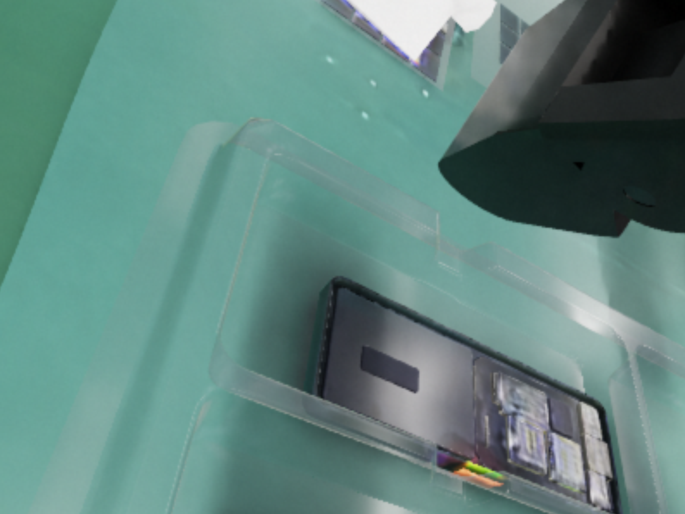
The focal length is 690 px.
- shallower of the spot at pixel (x=266, y=64) and the spot at pixel (x=616, y=263): The spot at pixel (x=266, y=64).
- shallower of the spot at pixel (x=513, y=18) and the spot at pixel (x=646, y=166): The spot at pixel (x=646, y=166).
- shallower of the spot at pixel (x=603, y=197) and the spot at pixel (x=641, y=226): The spot at pixel (x=603, y=197).
- camera range to the spot at pixel (x=587, y=156): 11.2 cm.
- range the spot at pixel (x=603, y=197) to the spot at pixel (x=616, y=263): 26.7 cm.
- spatial distance the spot at pixel (x=266, y=64) to the spot at pixel (x=513, y=18): 25.4 cm.
